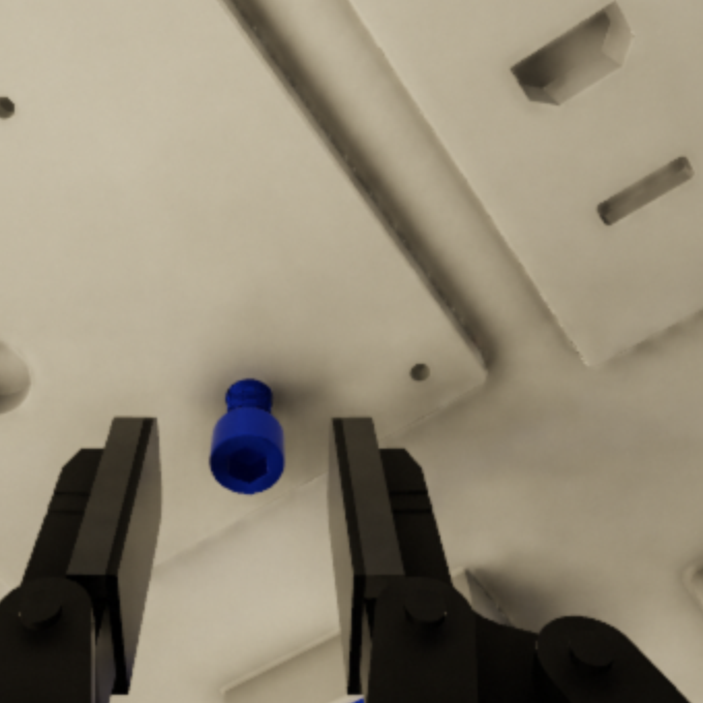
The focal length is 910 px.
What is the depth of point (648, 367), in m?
0.178
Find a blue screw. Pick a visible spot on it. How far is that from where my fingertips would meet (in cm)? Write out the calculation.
Where the fingertips would meet: at (243, 485), depth ≈ 14.9 cm
Blue screw: at (238, 447), depth ≈ 15.2 cm
Forward = object depth - fingertip depth = 15.2 - 14.9 = 0.3 cm
Right of the fingertips ≈ -0.1 cm
Down from the fingertips ≈ -0.6 cm
Straight-line distance = sqrt(forward^2 + right^2 + down^2) = sqrt(0.3^2 + (-0.1)^2 + (-0.6)^2) = 0.7 cm
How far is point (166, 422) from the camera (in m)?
0.174
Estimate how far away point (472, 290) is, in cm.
17.1
